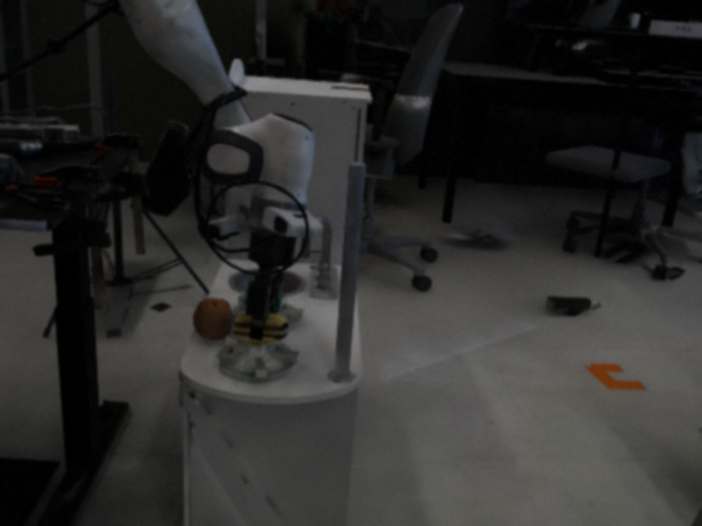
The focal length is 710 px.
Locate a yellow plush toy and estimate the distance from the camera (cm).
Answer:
(241, 333), 114.7 cm

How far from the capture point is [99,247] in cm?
118.8

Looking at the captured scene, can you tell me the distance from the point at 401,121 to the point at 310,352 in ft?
5.294

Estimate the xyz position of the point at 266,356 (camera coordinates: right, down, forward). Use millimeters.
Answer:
(-141, 157, 1191)

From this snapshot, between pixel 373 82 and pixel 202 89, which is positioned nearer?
pixel 202 89

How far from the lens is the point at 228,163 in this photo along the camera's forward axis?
3.556 ft

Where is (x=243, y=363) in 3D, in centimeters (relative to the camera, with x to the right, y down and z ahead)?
(-17.7, 16.6, 117.0)

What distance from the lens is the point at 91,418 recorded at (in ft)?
5.038

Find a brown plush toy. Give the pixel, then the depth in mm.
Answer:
(218, 314), 1238 mm

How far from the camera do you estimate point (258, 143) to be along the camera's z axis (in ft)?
3.565

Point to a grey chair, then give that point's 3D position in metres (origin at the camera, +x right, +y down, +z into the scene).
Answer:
(409, 132), at (0.219, -0.493, 2.679)

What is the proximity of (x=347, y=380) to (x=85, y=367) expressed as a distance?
0.635m

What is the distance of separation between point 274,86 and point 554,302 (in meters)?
1.490

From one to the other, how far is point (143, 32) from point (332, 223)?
0.647m

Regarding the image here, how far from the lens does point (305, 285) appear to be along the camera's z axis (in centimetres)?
151.4

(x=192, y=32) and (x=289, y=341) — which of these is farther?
(x=289, y=341)

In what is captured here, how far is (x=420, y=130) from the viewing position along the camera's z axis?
267.4cm

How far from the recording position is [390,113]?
106.11 inches

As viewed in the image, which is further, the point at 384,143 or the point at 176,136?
the point at 176,136

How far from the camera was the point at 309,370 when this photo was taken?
1.180 meters
